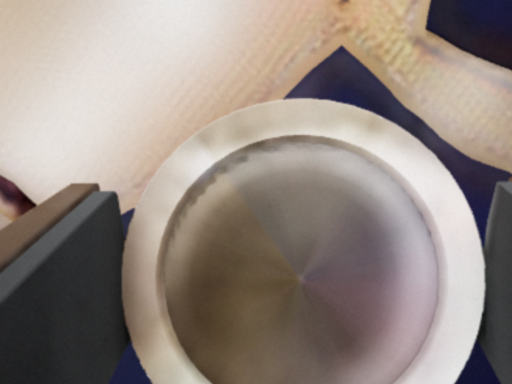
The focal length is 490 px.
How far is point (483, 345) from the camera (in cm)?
7.2
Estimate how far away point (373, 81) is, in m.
0.200
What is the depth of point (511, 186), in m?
0.064
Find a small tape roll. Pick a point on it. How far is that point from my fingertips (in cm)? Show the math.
Where the fingertips would meet: at (300, 258), depth ≈ 7.4 cm
Small tape roll: at (296, 291), depth ≈ 7.3 cm
Ahead = object depth - fingertip depth = 7.3 - 7.4 = -0.1 cm
Right of the fingertips ≈ -0.1 cm
Down from the fingertips ≈ 0.5 cm
Straight-line distance = sqrt(ahead^2 + right^2 + down^2) = sqrt((-0.1)^2 + (-0.1)^2 + 0.5^2) = 0.5 cm
